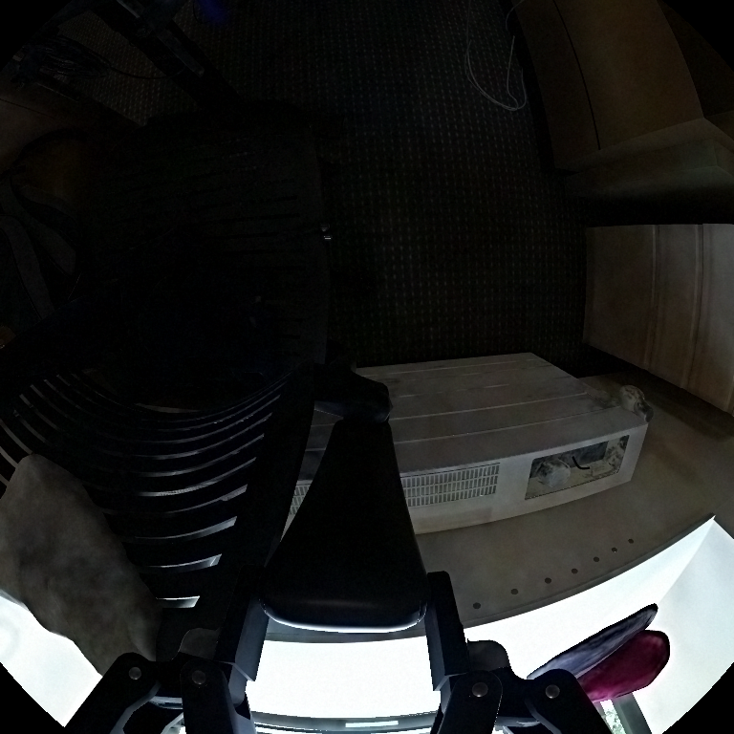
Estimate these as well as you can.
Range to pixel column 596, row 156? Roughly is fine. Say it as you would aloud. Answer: Twenty-one inches
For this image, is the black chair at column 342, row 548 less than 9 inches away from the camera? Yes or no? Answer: Yes
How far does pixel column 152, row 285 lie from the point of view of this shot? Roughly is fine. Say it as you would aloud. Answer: Sixteen inches
